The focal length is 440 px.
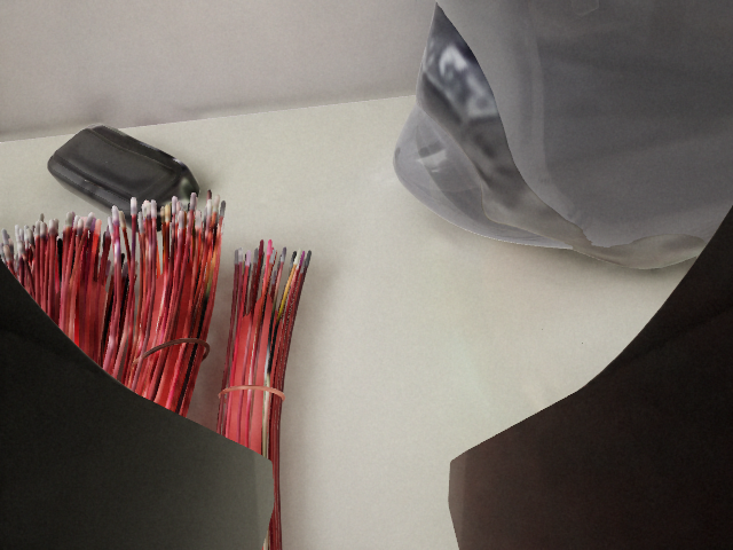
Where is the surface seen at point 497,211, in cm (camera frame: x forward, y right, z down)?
(19.6, 5.8, -2.8)

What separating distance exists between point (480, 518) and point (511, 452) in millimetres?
22

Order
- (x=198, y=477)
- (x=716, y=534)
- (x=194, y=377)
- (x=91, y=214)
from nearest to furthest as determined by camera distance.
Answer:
(x=716, y=534)
(x=198, y=477)
(x=194, y=377)
(x=91, y=214)

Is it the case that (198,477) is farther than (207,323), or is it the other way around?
(207,323)

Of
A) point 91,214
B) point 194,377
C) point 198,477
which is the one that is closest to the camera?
point 198,477

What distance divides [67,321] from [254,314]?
0.07 metres

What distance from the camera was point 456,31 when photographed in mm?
172

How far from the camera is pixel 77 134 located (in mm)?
303

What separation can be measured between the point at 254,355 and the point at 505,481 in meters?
0.14

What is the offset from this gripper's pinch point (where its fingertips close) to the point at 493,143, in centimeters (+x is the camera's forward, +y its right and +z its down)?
(7.3, 5.1, -9.9)

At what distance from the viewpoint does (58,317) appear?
18.5cm

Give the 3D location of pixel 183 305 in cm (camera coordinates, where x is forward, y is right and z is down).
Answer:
(18.6, -7.7, 1.3)

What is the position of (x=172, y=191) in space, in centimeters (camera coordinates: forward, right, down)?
(26.6, -11.7, -5.0)

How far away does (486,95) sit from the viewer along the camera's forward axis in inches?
6.68

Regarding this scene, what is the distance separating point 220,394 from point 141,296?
5.5 cm

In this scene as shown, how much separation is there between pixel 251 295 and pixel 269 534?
0.10 meters

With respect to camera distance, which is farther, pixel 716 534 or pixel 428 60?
pixel 428 60

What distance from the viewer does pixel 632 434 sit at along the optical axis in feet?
0.12

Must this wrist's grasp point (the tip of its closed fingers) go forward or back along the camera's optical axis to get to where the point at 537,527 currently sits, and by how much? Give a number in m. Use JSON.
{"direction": "back", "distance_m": 0.048}

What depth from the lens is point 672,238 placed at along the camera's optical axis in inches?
7.06

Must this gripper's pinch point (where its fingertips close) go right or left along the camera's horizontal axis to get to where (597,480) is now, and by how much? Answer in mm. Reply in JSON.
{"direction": "right", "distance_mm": 23}

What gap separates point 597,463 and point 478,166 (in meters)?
0.16

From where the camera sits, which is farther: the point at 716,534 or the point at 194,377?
the point at 194,377

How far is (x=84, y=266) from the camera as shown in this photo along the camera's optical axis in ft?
0.66

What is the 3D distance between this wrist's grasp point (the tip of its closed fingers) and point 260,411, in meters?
0.09

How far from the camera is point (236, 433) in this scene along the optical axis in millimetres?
173

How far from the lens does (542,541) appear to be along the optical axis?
0.05 m
